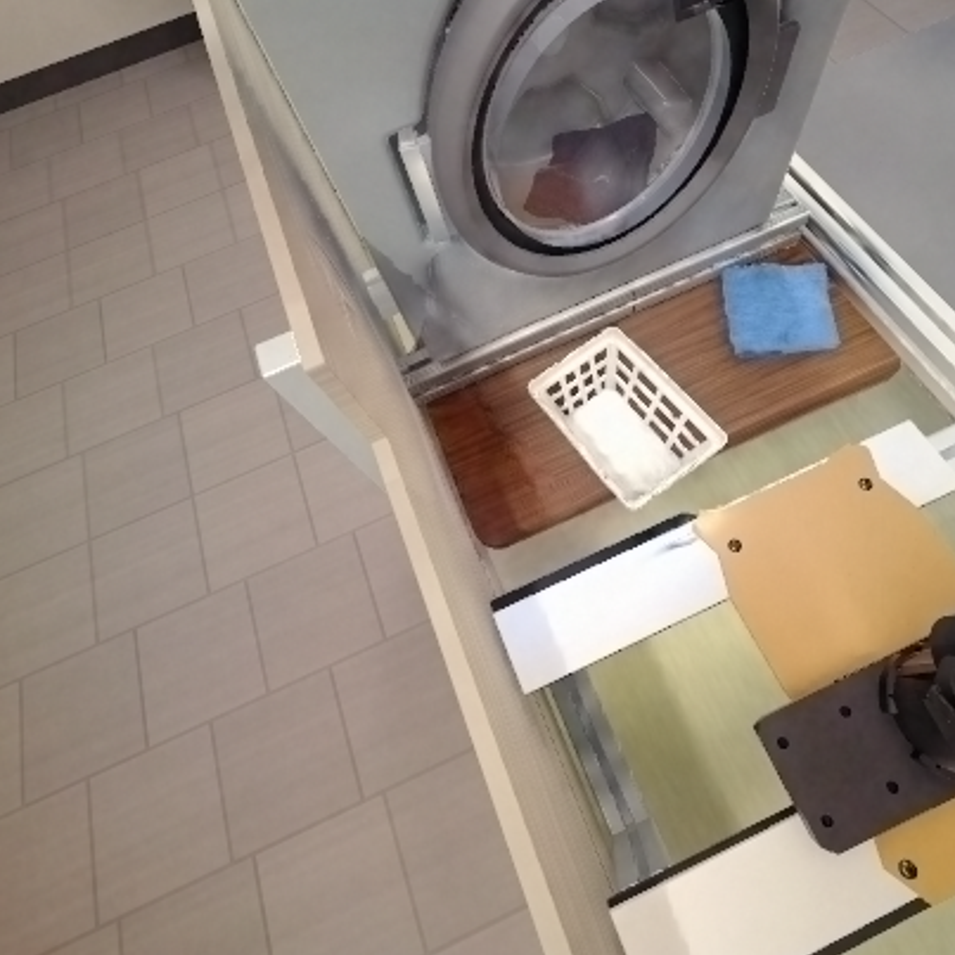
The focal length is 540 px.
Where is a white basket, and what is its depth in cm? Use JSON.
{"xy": [612, 437], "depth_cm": 50.9}
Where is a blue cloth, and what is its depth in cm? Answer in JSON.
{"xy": [780, 292], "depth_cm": 54.5}
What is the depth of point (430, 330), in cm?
47.5
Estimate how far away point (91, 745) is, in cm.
129.3
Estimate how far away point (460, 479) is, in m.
0.511
